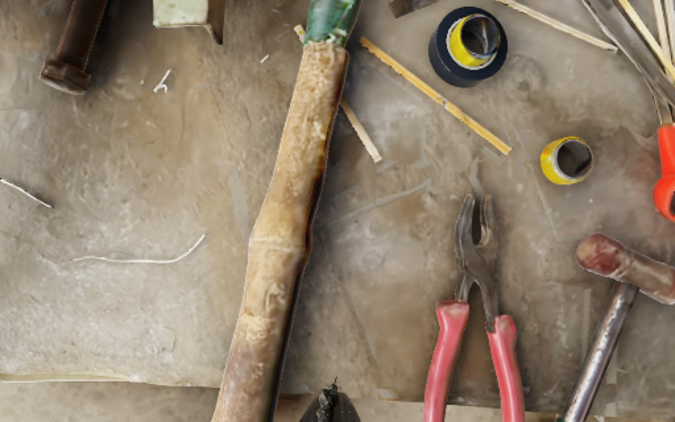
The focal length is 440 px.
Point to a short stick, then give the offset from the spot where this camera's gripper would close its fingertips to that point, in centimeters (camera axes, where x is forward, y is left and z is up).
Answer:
[489,137], offset (25.0, -11.9, 9.9)

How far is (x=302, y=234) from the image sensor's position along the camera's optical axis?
0.925ft

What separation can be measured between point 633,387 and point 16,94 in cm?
50.4

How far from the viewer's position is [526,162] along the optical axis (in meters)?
0.35

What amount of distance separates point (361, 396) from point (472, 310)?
0.342 ft

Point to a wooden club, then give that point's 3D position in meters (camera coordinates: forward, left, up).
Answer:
(314, 107), at (0.286, 0.015, 0.067)

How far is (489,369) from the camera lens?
1.093ft

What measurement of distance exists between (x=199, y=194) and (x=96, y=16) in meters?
0.14

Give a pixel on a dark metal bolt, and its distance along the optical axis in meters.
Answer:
(90, 13), 0.289 meters

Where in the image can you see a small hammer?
(647, 272)

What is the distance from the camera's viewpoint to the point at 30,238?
0.29 meters

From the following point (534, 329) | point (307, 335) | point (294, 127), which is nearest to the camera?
point (294, 127)

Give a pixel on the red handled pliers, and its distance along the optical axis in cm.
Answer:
(440, 369), 31.2 cm

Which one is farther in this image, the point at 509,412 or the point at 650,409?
the point at 650,409

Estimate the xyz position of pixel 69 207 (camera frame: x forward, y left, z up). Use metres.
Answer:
(0.296, 0.180, 0.002)

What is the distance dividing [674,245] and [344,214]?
27.6 cm

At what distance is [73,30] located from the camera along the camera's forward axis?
0.933 feet

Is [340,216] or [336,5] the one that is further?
[340,216]

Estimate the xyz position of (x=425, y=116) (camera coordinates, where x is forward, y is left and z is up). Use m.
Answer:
(0.338, -0.067, 0.072)

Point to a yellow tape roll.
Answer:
[571, 143]

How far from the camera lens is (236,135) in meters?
0.32

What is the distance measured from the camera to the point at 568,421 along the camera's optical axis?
329 mm

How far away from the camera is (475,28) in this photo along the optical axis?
1.090 feet
